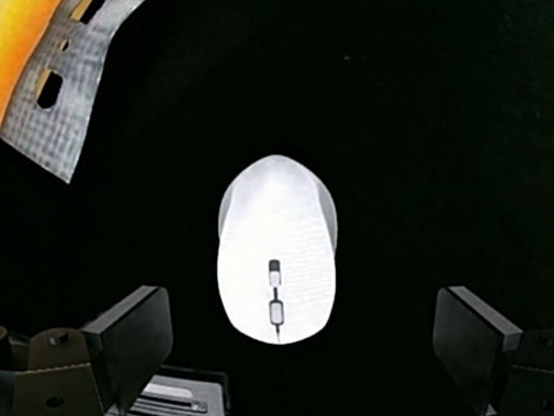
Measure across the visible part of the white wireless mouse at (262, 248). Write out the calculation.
Physical size ≈ 5.6 cm
Edges: (219, 247), (335, 250)
Size in pixels = √((335 - 219)² + (250 - 247)²) = 116 px
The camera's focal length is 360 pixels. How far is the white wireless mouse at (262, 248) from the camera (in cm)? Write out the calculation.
Distance from the camera = focal length · physical size / size in pixels = 360 · 5.6 / 116 = 17.4 cm
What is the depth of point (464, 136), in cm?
19.2
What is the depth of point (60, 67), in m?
0.143
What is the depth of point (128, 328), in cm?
7.3
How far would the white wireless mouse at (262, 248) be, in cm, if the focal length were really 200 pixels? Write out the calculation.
Distance from the camera = focal length · physical size / size in pixels = 200 · 5.6 / 116 = 9.7 cm
